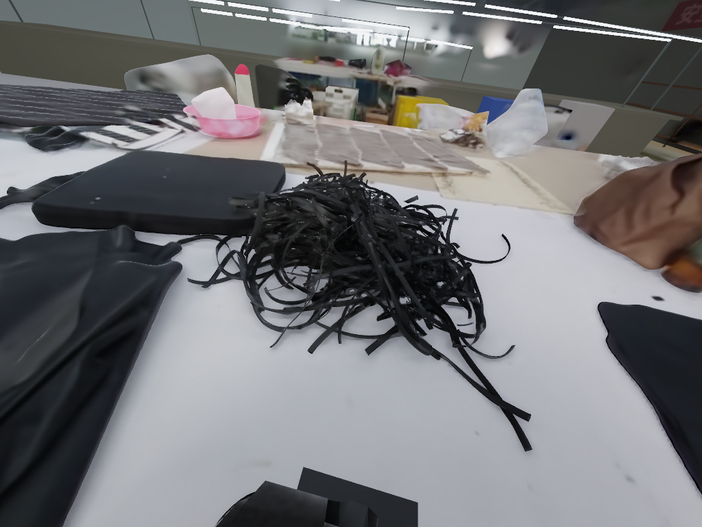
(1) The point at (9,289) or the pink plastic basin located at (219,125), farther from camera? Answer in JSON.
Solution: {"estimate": "pink plastic basin located at (219,125)"}
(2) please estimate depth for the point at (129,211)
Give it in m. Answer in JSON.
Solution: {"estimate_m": 0.459}
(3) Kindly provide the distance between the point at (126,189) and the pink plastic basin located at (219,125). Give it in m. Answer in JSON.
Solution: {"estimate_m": 0.493}
